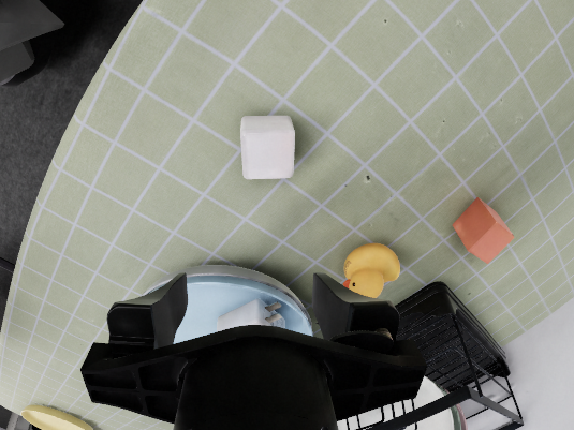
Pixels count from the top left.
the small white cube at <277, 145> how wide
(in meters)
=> 0.032 meters
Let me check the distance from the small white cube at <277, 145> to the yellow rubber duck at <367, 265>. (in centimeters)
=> 13.8 centimeters
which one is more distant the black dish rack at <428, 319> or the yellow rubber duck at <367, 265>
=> the black dish rack
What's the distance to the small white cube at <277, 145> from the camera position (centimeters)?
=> 20.7 centimeters
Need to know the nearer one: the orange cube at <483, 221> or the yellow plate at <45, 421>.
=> the orange cube
